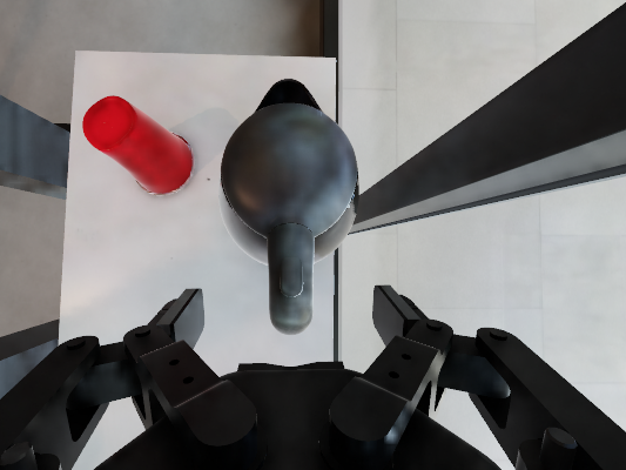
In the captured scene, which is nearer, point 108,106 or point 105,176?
point 108,106

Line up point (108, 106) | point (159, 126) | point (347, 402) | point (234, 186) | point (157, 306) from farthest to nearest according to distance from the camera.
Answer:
point (157, 306) → point (159, 126) → point (108, 106) → point (234, 186) → point (347, 402)

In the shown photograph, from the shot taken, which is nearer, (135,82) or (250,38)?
(135,82)

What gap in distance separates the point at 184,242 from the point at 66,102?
1.19 meters

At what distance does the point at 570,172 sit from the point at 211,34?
1.39m

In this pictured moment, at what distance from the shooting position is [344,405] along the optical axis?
0.196ft

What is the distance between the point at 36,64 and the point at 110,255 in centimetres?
129.5

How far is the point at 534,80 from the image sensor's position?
0.543 feet

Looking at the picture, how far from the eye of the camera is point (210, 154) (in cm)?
43.2

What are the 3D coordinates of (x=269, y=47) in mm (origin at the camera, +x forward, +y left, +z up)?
(1201, 185, 776)

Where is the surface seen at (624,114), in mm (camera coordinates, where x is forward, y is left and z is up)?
(124, -121, 47)

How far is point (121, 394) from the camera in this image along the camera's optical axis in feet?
0.30

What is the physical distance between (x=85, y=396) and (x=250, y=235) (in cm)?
17.1

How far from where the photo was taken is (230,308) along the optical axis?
1.394 ft

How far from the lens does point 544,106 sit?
160 mm

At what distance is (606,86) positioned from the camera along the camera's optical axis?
0.13m

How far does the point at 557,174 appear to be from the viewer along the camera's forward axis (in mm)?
194

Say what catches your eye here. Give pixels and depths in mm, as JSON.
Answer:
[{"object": "red cup", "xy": [150, 148], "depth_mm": 337}, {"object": "black kettle", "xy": [300, 180], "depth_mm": 224}]
